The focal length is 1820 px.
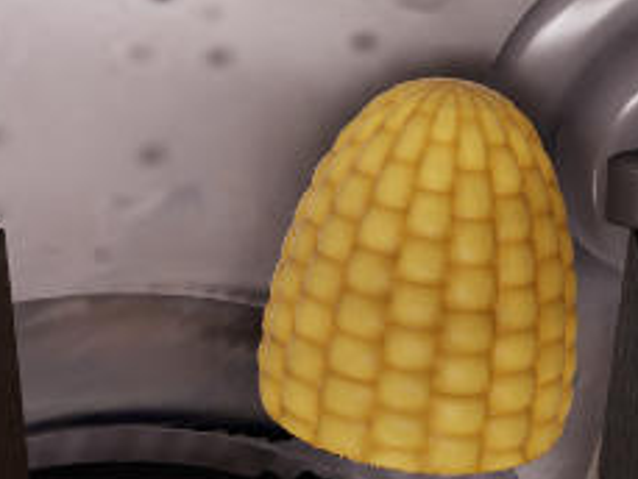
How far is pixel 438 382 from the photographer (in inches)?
7.30

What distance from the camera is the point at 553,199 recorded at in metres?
0.192

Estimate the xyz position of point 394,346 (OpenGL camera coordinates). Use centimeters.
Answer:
(0.8, -1.1, -18.5)

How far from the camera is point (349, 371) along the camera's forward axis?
187mm

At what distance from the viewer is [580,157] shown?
207 mm

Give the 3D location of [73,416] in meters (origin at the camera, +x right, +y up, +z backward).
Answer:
(-0.028, -0.020, -0.208)

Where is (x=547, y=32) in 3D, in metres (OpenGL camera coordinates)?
(0.025, 0.023, -0.203)

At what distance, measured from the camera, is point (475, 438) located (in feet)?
0.616

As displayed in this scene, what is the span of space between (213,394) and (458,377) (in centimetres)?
3.9

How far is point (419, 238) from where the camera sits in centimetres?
18.4

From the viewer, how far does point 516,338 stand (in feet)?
0.612

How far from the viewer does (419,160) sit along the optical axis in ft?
0.609

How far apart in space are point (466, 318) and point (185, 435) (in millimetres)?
51

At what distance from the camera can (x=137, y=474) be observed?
210 millimetres
